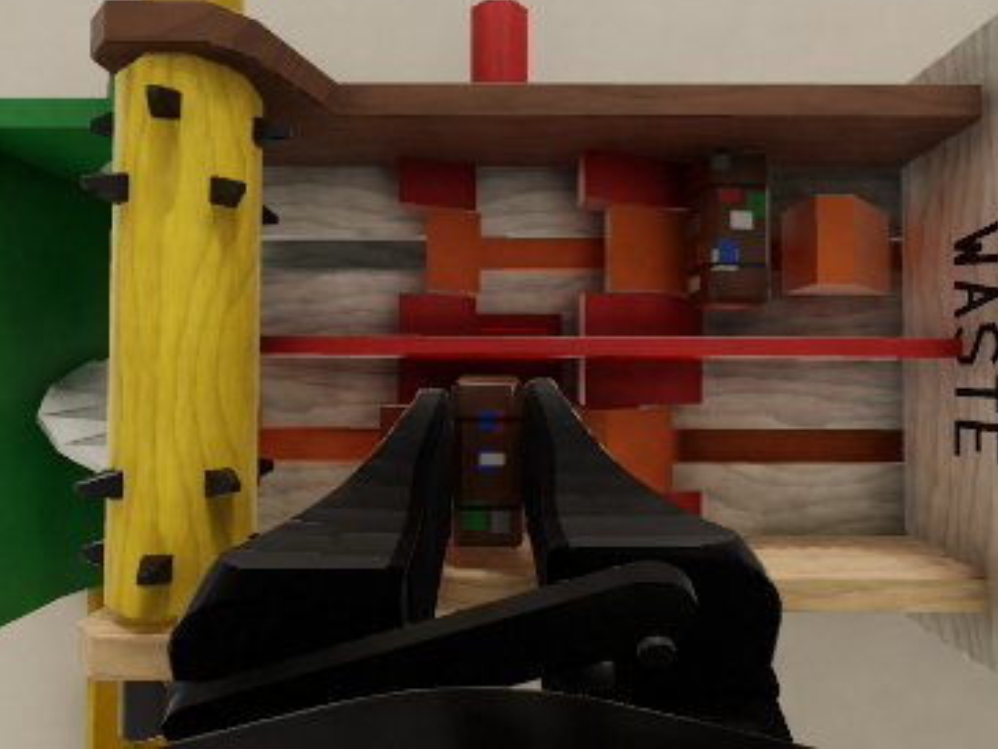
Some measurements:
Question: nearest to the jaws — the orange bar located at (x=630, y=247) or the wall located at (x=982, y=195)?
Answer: The orange bar

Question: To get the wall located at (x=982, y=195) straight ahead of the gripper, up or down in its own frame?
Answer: Up

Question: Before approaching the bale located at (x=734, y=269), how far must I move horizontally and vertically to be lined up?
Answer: 0.055m right, 0.026m up

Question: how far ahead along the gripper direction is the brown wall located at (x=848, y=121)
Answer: About 0.028m

